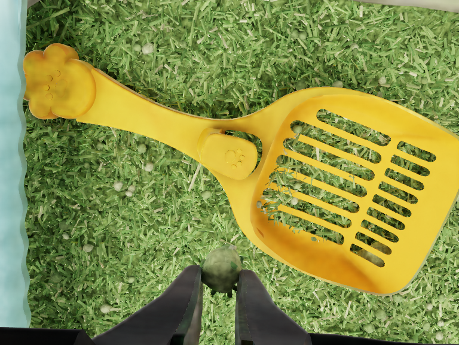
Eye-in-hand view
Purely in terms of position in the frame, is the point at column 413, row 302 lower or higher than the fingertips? lower
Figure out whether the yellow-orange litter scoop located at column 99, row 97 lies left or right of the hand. left
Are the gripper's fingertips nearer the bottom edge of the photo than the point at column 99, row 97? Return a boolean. true
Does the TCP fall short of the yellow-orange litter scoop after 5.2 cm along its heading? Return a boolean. true
